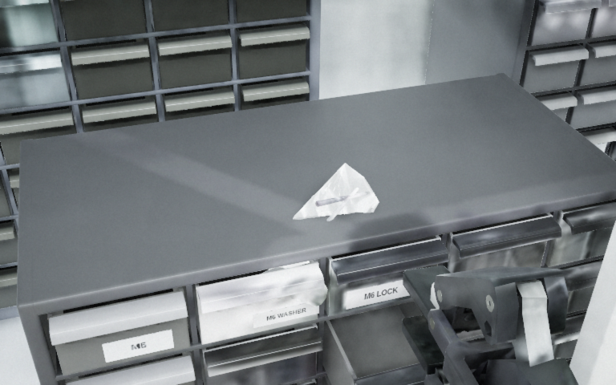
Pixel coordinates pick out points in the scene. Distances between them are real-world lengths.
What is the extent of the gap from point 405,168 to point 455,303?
0.17m

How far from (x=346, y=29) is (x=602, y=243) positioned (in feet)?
1.28

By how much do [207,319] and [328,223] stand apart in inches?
3.21

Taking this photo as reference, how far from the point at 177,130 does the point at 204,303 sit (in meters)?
0.15

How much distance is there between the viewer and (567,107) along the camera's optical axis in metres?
0.64

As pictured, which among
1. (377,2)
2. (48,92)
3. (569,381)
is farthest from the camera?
(377,2)

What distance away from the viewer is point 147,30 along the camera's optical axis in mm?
506

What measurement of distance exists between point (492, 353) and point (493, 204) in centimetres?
13.7

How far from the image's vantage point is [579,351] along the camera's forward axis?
0.41 metres

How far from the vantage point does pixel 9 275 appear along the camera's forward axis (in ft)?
1.88

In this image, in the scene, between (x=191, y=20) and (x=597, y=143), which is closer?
(x=191, y=20)

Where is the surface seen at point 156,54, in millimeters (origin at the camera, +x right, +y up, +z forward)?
(-111, 101, 522)

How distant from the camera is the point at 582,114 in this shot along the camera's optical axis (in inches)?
26.08

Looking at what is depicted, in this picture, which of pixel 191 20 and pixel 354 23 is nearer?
pixel 191 20

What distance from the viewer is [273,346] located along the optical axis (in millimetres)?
389

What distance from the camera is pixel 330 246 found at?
0.37 metres

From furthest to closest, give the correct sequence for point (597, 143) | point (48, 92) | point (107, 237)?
point (597, 143) → point (48, 92) → point (107, 237)

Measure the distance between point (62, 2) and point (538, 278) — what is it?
368 mm

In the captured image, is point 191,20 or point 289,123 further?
point 191,20

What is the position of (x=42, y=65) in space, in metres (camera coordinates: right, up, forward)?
(-0.180, 0.086, 0.484)

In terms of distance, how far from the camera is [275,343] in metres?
0.39

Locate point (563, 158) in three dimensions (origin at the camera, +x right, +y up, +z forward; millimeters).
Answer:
(158, 21, 442)

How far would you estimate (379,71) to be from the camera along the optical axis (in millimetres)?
780
